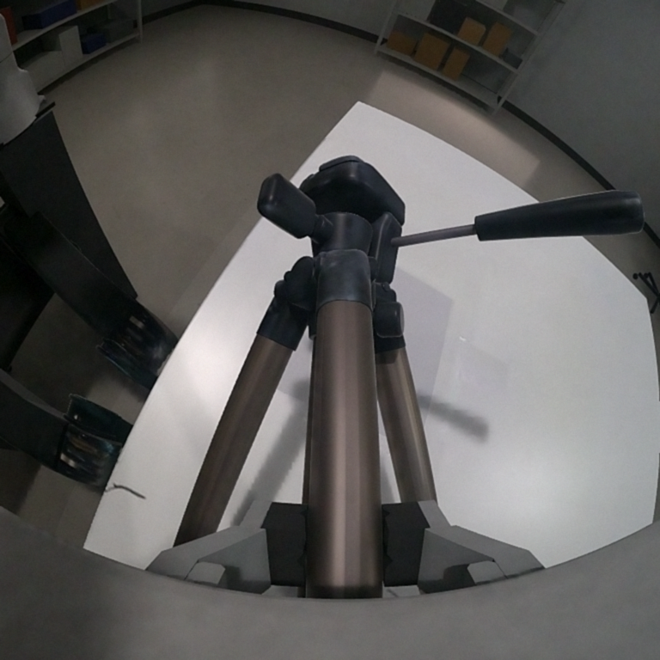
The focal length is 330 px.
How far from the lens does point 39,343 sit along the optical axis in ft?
2.779

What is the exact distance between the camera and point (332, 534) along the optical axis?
0.067 m

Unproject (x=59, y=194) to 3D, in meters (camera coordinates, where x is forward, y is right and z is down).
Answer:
(0.479, -0.561, -0.281)

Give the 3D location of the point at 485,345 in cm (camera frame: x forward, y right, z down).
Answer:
(34.0, 17.4, 1.8)

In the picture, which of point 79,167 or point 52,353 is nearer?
point 52,353

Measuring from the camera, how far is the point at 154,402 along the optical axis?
0.792ft

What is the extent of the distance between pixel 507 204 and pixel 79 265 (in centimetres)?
73.0

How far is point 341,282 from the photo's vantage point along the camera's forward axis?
115mm

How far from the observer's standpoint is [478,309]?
356 millimetres

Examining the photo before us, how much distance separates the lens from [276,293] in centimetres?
15.2

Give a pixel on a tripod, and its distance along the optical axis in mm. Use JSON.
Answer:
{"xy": [331, 285], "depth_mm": 114}

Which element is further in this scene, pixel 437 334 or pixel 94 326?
pixel 94 326

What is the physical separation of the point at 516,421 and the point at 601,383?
0.212 meters

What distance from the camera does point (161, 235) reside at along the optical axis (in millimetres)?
1115

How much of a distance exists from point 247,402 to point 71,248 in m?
0.548

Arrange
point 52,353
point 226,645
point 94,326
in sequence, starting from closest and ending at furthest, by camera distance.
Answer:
point 226,645, point 94,326, point 52,353

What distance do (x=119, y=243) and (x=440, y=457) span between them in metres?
1.286

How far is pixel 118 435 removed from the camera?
17.63 inches
